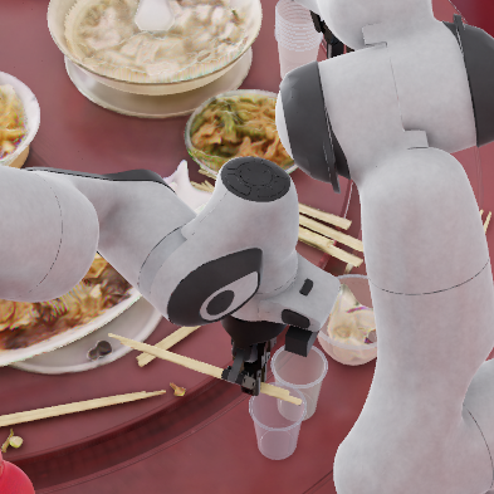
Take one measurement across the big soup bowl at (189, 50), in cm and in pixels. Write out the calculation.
Actual size ≈ 30.2 cm
Edges: (47, 20), (261, 20)
Size in pixels = 261 - 47 = 214 px
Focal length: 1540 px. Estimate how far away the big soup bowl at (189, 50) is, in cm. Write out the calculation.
Depth = focal length · actual size / size in pixels = 1540 · 30.2 / 214 = 217.3 cm
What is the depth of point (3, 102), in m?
2.102
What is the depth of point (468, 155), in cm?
221.8
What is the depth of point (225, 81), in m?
2.245
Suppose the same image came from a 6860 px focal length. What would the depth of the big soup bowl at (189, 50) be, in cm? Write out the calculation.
Depth = focal length · actual size / size in pixels = 6860 · 30.2 / 214 = 968.1 cm
